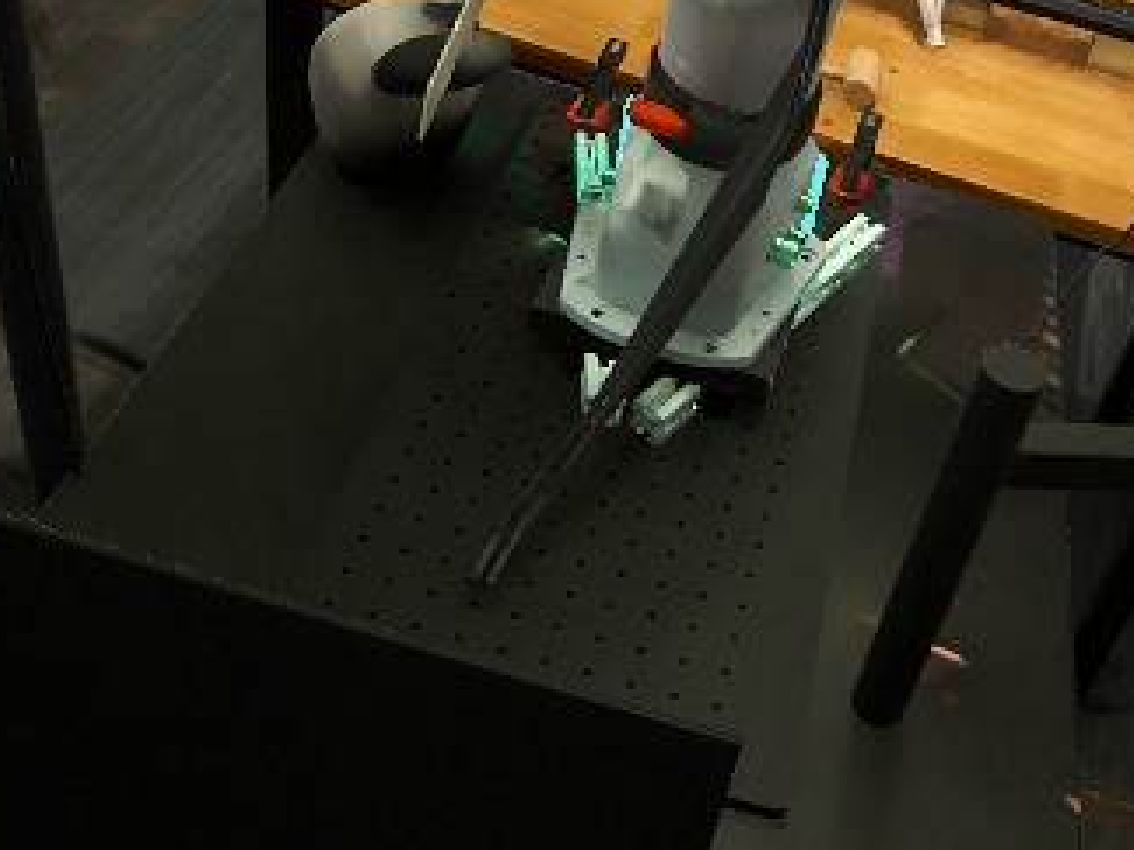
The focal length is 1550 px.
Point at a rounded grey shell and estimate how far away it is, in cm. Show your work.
Pixel: (418, 64)
Endpoints: (318, 133), (500, 35)
Size in the image = √((500 - 318)² + (133 - 35)²) = 207 px
Physical size ≈ 15.6 cm
Distance = focal length × physical size / size in the image = 1550 × 15.6 / 207 = 116.8 cm
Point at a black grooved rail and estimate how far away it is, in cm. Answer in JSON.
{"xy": [1118, 54], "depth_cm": 161.3}
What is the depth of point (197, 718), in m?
0.633
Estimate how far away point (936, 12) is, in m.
1.573
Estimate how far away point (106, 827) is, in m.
0.666
